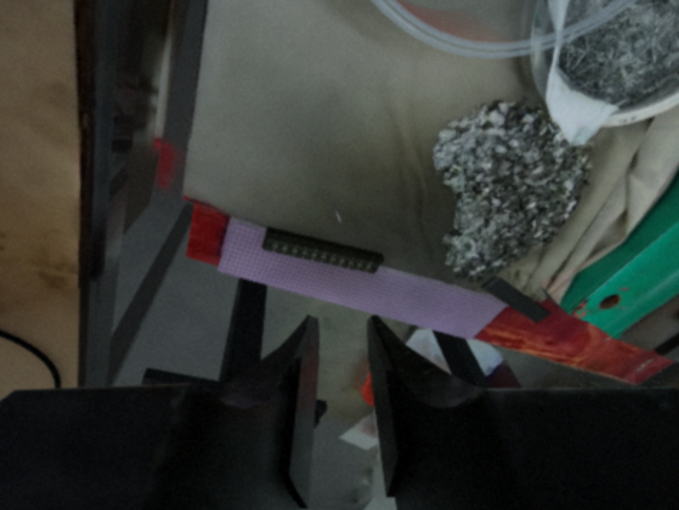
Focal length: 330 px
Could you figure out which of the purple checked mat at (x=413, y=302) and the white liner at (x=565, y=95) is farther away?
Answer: the purple checked mat
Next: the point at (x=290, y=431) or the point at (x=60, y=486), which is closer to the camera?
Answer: the point at (x=60, y=486)
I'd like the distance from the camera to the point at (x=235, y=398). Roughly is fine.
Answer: 7 cm
